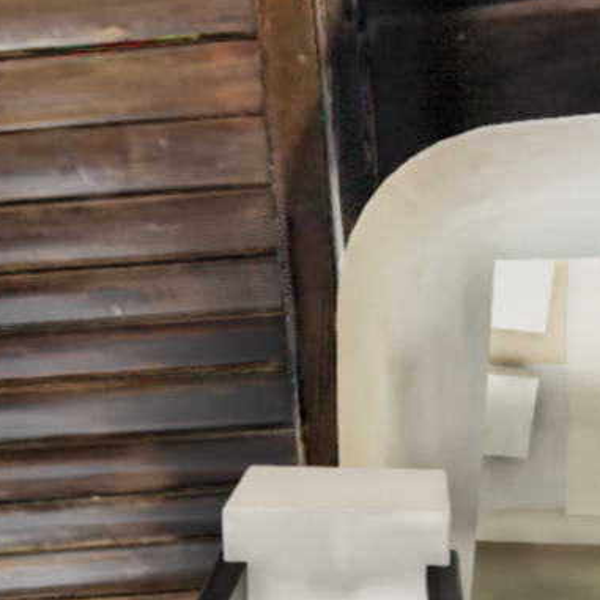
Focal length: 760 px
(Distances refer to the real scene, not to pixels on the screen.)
Input: Compute the norm of the vector from pixel <104, 273> to pixel <522, 386>. Reply in plain English.
Output: roughly 9.6 inches
Input: Compute the norm of the vector from the block located at <314, 567> to pixel <8, 90>. Reply in plain English.
Output: roughly 14.5 inches
Input: Compute the norm of the vector from pixel <210, 586> to pixel <511, 392>. Reply in plain English.
Output: roughly 12.1 inches
Input: Compute the norm of the vector from pixel <405, 33> to pixel <293, 109>. Reply in plain English.
Output: roughly 8.1 inches
